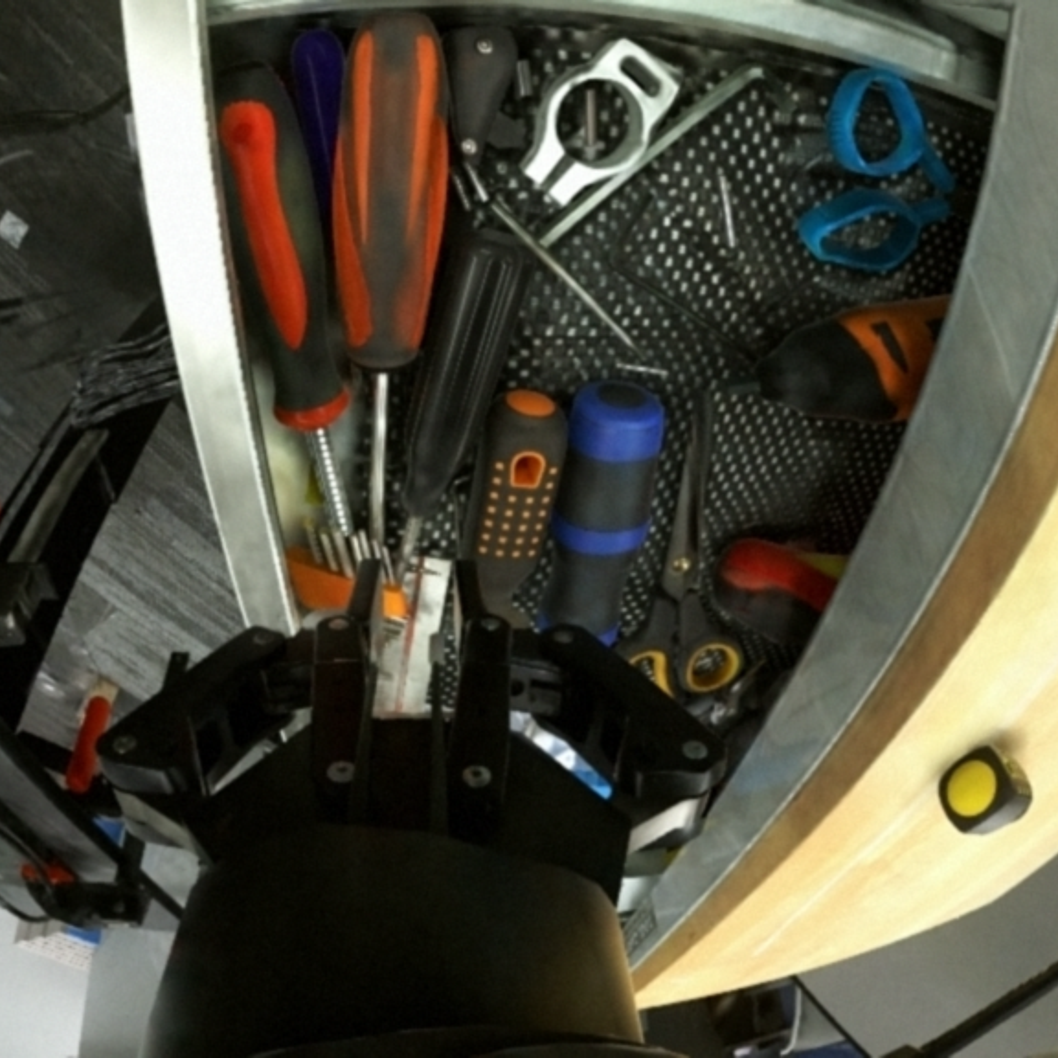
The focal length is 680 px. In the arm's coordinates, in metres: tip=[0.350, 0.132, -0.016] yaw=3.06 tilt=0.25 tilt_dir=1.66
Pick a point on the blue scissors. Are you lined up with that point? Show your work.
Blue scissors: pixel (897, 90)
Where the gripper would land: (416, 515)
Gap right in the image ≈ 0.154 m
Gap up in the image ≈ 0.162 m
Image right, in the arm's axes = (cos(yaw), sin(yaw)) = (cos(3.06), sin(3.06)) = (-0.997, 0.082)
Image up, in the arm's axes = (-sin(yaw), cos(yaw)) = (-0.082, -0.997)
Move = gap right × image right + gap up × image up = 0.154 × (-0.997, 0.082) + 0.162 × (-0.082, -0.997) = (-0.167, -0.149) m
Target = tip + move = (0.350, 0.132) + (-0.167, -0.149) = (0.183, -0.017) m
Distance to move = √((-0.167)² + (-0.149)²) = 0.224 m
Lined up (within 0.02 m)? 0.224 ≥ 0.02, so no
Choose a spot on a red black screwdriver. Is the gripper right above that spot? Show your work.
Red black screwdriver: pixel (300, 362)
Where the gripper would land: (416, 515)
Gap right in the image ≈ -0.035 m
Gap up in the image ≈ 0.061 m
Image right, in the arm's axes = (cos(yaw), sin(yaw)) = (cos(3.06), sin(3.06)) = (-0.997, 0.082)
Image up, in the arm's axes = (-sin(yaw), cos(yaw)) = (-0.082, -0.997)
Move = gap right × image right + gap up × image up = -0.035 × (-0.997, 0.082) + 0.061 × (-0.082, -0.997) = (0.030, -0.064) m
Target = tip + move = (0.350, 0.132) + (0.030, -0.064) = (0.380, 0.068) m
Distance to move = √(0.030² + (-0.064)²) = 0.071 m
Lined up (within 0.02 m)? 0.071 ≥ 0.02, so no
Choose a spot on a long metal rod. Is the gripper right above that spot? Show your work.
Long metal rod: pixel (605, 186)
Where the gripper would land: (416, 515)
Gap right in the image ≈ 0.059 m
Gap up in the image ≈ 0.113 m
Image right, in the arm's axes = (cos(yaw), sin(yaw)) = (cos(3.06), sin(3.06)) = (-0.997, 0.082)
Image up, in the arm's axes = (-sin(yaw), cos(yaw)) = (-0.082, -0.997)
Move = gap right × image right + gap up × image up = 0.059 × (-0.997, 0.082) + 0.113 × (-0.082, -0.997) = (-0.068, -0.108) m
Target = tip + move = (0.350, 0.132) + (-0.068, -0.108) = (0.282, 0.024) m
Distance to move = √((-0.068)² + (-0.108)²) = 0.128 m
Lined up (within 0.02 m)? 0.128 ≥ 0.02, so no
